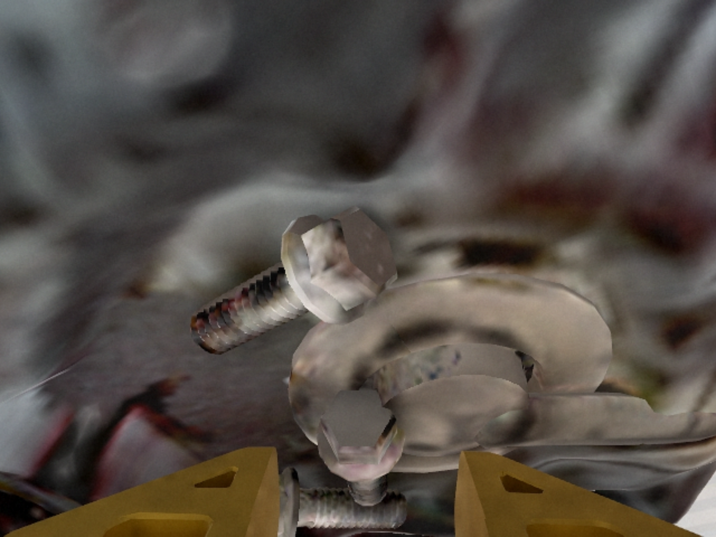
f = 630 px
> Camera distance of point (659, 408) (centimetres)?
10.0 centimetres.
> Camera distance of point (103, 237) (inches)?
Around 2.7 inches.
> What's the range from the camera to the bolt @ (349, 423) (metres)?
The bolt @ (349, 423) sits about 0.091 metres away.
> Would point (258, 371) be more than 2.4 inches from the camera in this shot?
Yes
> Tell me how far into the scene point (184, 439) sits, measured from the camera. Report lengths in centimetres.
Depth: 11.0 centimetres.
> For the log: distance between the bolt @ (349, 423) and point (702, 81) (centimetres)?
6.3 centimetres
